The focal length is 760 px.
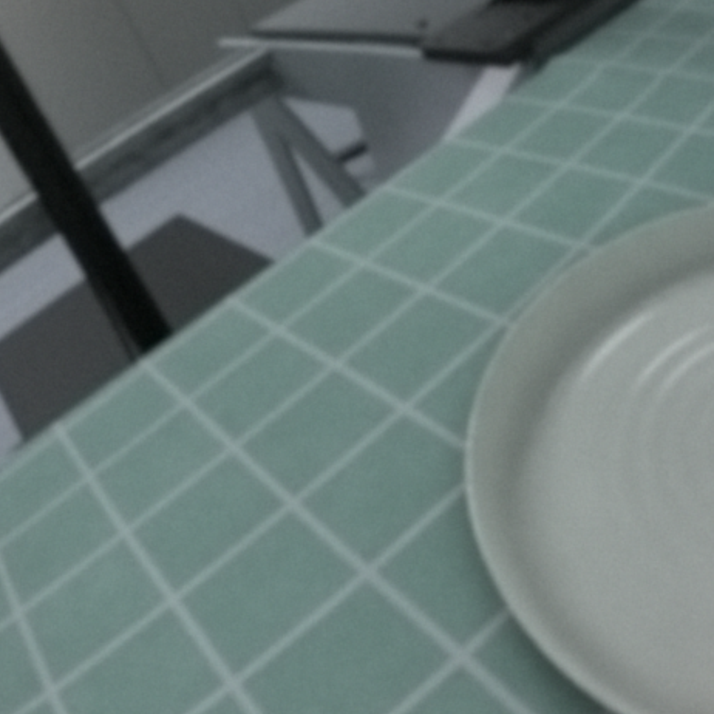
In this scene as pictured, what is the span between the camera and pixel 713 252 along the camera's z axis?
24.2cm

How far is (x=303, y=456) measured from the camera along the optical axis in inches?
9.67

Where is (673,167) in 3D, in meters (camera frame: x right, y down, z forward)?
(0.134, -0.076, 0.296)

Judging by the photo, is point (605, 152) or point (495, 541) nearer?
point (495, 541)

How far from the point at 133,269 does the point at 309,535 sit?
0.38 m

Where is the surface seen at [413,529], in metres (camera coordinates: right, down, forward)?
(0.017, 0.048, 0.210)

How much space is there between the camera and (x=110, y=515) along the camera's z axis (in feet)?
0.83

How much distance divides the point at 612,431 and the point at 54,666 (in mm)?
178

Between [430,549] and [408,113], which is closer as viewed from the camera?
[430,549]

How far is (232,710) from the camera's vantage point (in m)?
0.18

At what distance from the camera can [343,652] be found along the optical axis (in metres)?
0.19

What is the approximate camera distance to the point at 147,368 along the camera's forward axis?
0.31 metres

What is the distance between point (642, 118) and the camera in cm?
33.3

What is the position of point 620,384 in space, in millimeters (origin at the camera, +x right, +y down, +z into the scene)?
(79, 8, 220)

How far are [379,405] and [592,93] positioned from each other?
220 millimetres

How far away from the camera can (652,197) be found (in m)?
0.29

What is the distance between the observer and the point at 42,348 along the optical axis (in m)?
0.81

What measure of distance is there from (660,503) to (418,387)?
0.09m

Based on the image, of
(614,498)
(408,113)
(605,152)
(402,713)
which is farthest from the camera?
(408,113)

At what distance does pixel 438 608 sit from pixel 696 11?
0.39 meters

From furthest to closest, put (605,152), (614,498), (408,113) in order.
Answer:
1. (408,113)
2. (605,152)
3. (614,498)

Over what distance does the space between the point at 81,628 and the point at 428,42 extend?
0.38 m
